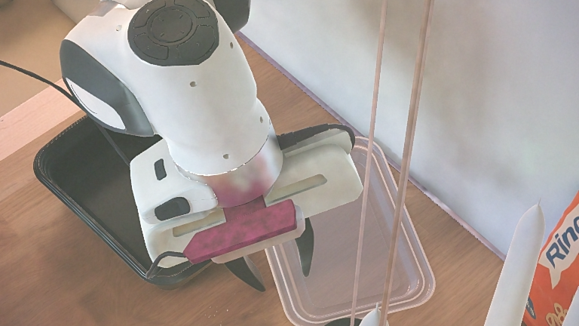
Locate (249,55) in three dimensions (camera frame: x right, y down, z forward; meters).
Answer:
(-0.046, -0.123, 1.337)

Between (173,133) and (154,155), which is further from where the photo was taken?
(154,155)

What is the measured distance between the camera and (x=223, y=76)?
882mm

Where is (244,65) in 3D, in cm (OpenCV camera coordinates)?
(-3.5, -7.6, 90.7)

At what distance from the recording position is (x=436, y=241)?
3.899 feet

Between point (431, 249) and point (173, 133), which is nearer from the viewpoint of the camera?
point (173, 133)

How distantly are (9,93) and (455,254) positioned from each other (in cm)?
65.3

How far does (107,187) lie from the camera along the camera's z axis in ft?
4.010

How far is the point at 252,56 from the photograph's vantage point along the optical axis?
133.6 centimetres

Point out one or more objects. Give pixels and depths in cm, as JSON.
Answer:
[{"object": "white candle", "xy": [513, 286], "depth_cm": 68.5}]

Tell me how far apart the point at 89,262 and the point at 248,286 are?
0.162 meters

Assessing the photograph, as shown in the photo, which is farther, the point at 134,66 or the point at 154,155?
the point at 154,155

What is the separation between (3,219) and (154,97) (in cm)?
38.2

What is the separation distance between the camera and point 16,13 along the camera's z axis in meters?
1.599

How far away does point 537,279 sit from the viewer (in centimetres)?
108.0

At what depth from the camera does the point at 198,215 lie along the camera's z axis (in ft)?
3.282

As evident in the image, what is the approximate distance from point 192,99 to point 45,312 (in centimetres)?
36.1

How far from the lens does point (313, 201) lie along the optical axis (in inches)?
41.02
